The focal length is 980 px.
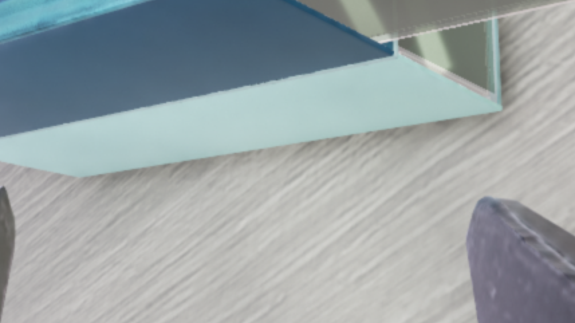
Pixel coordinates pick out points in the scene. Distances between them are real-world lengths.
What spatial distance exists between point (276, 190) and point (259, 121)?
55 millimetres

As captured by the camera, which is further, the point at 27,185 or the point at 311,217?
the point at 27,185

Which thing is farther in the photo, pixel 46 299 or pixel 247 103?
pixel 46 299

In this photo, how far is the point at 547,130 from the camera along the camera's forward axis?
1.164ft

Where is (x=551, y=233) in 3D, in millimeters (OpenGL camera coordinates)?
(34, -9, -127)

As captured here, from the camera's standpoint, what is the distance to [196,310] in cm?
44.0

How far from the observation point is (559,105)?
35.4 cm

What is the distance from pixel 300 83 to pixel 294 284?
0.114m

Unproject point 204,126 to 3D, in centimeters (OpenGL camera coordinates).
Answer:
(-3.3, 1.4, -38.6)

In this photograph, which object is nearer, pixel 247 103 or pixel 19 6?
pixel 19 6

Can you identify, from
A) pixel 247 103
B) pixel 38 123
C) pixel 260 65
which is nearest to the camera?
pixel 260 65

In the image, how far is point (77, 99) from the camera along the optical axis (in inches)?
13.70

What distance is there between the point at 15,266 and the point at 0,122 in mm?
159

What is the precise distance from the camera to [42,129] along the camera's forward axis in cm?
39.2

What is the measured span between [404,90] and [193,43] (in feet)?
0.273

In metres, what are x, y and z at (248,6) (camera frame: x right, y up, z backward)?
(-0.010, 0.041, -0.256)

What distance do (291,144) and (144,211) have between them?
90 millimetres

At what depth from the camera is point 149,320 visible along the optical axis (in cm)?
45.5

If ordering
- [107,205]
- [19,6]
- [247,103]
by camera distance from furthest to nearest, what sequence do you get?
[107,205] → [247,103] → [19,6]

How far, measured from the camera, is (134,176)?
0.477 m

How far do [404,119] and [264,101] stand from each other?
0.059 meters

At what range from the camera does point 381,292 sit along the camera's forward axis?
0.385m

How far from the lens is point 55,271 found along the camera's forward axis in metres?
0.500
